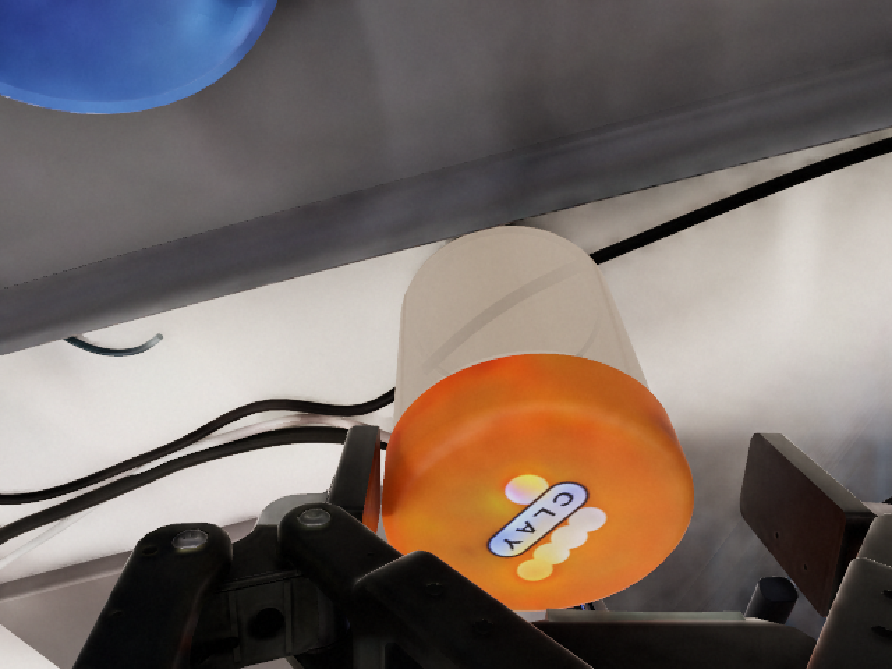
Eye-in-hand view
Input: Up-down offset from the TCP line to the spot at column 862, row 152, per the wrist camera (m)? A rough figure will do. Positive means up.
Output: 0.07
Input: I need the approach-axis distance from the fingertips to the spot at column 862, row 152. In m, please. A rough figure will do.
Output: 0.04
Input: Am I closer to the spot at column 392, row 361 or to the spot at column 286, row 416?
Output: spot at column 392, row 361
Input: How far laterally do the gripper fingers have to travel to be aligned with the spot at column 862, row 152 (m)? A rough figure will do. Count left as positive.
Output: -0.09
